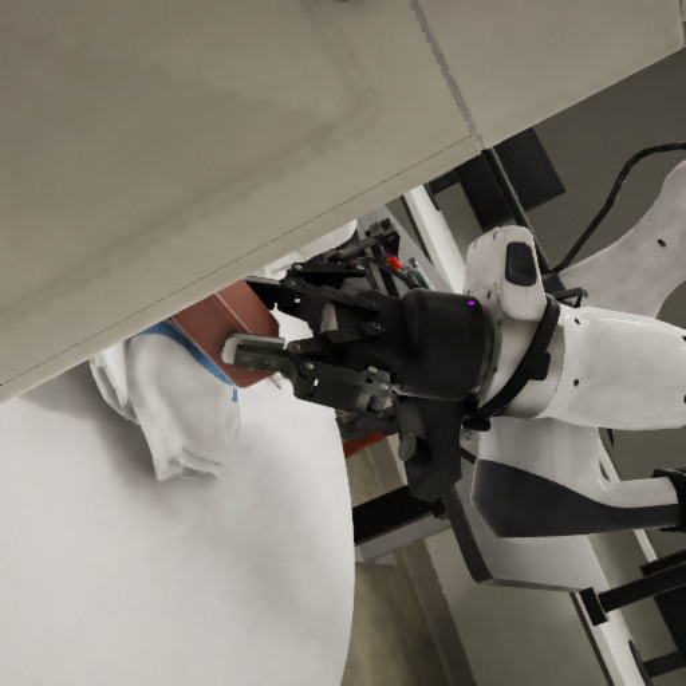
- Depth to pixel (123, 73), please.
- Pixel (123, 73) sits about 8.2 inches away.
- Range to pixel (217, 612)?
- 20.6 inches or so.
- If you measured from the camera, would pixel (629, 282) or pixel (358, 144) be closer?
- The nearer one is pixel (358, 144).
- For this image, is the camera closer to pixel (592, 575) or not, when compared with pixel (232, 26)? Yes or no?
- No
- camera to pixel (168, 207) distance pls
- 9.8 inches or so.
